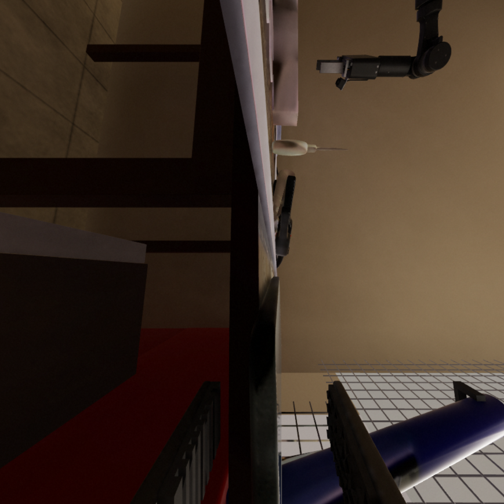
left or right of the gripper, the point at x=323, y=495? right
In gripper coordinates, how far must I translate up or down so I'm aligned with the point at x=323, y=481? down: 0.257 metres
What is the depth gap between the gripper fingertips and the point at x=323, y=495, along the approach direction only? 0.181 metres
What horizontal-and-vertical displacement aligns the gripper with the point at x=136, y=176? left: 0.173 metres, up: 0.151 metres
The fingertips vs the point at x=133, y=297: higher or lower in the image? lower
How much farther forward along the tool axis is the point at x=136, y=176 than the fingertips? 0.166 metres
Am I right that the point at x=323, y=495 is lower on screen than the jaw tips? yes
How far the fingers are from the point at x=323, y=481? 0.327 metres
